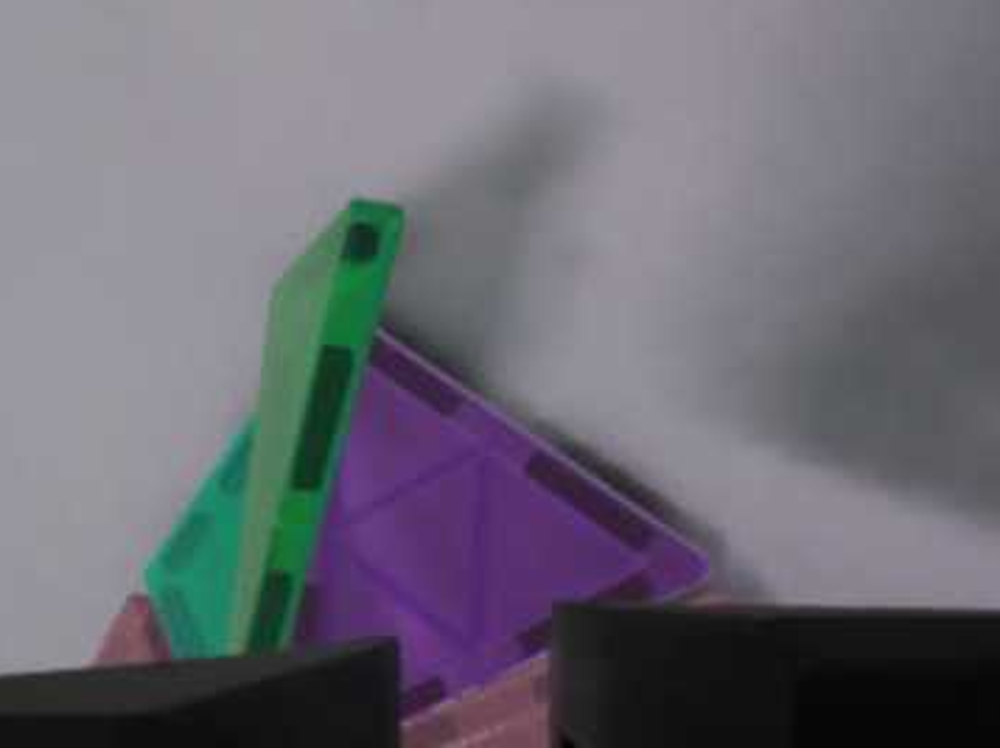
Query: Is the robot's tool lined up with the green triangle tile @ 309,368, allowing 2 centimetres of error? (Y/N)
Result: N
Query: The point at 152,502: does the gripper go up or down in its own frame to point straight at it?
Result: For pointing at the point at 152,502, the required vertical shift in the end effector's frame is down.
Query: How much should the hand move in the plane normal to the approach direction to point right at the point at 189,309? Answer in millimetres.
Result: Aligning the claw with the point at 189,309 in gripper coordinates takes 50 millimetres left and 19 millimetres up.
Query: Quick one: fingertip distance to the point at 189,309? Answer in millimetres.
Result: Close to 119 millimetres.
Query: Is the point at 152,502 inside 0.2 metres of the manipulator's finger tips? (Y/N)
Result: Y
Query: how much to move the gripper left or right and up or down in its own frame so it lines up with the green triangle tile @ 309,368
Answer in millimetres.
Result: Move the gripper 18 millimetres left and 24 millimetres up.
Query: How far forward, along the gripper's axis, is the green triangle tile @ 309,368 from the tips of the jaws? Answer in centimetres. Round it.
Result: Around 3 centimetres to go.
